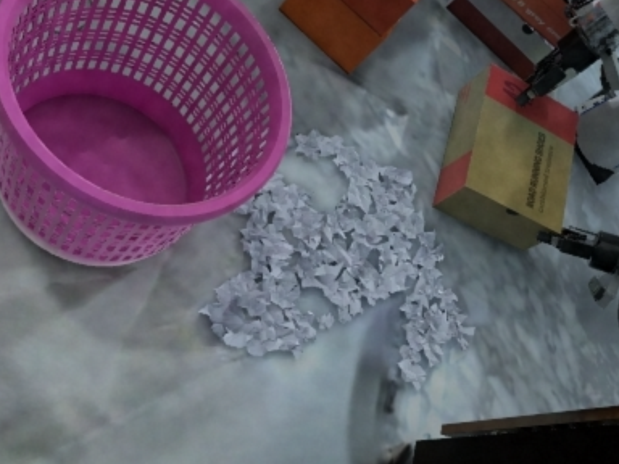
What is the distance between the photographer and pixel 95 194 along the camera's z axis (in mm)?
746

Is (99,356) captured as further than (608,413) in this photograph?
Yes

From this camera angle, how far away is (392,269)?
1.27m

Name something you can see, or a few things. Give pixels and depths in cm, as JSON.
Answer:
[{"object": "pink plastic waste basket", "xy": [108, 174], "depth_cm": 109.9}, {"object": "paper scrap", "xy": [386, 265], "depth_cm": 126.1}]

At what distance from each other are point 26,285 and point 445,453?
0.67 metres

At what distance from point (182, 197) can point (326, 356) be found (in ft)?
1.12

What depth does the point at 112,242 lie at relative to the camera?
90.9cm

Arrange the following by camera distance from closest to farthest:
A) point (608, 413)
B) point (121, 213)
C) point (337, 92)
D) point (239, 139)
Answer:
point (121, 213), point (608, 413), point (239, 139), point (337, 92)

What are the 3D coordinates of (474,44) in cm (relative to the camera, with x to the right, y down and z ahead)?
(35.9, -40.7, 154.9)

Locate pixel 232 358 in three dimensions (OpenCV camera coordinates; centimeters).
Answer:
(-11.6, 19.4, 110.0)

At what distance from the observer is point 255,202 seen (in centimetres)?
118.7

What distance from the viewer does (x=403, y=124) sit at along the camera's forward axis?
4.564 feet

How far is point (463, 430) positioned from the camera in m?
1.09

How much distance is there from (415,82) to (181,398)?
775 millimetres

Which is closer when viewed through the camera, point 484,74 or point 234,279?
point 234,279

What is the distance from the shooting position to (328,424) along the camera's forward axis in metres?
1.14

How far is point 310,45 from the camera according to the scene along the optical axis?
134.3 cm

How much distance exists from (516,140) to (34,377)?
0.92 meters
